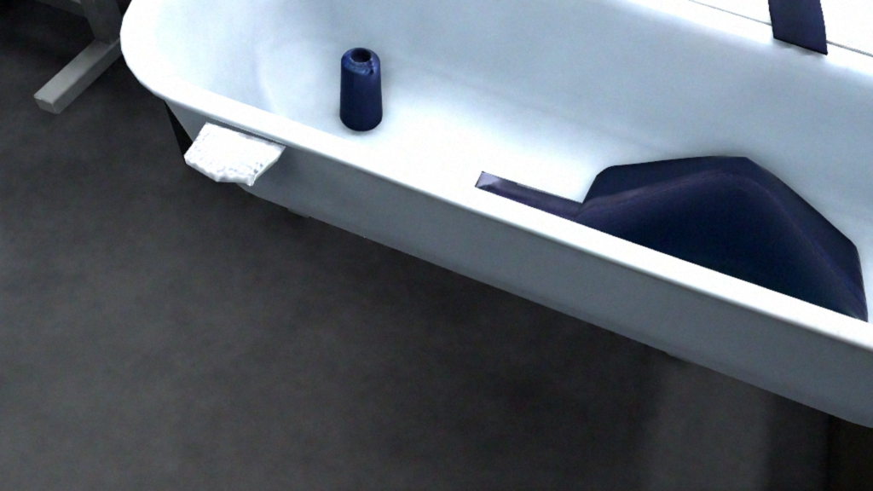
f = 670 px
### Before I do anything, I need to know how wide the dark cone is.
49 millimeters

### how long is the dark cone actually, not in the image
105 millimeters

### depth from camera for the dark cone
780 millimeters

